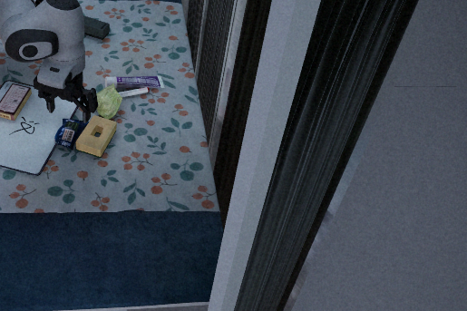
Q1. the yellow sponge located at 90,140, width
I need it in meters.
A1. 0.07

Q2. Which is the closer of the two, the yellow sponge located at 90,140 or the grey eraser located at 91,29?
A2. yellow sponge

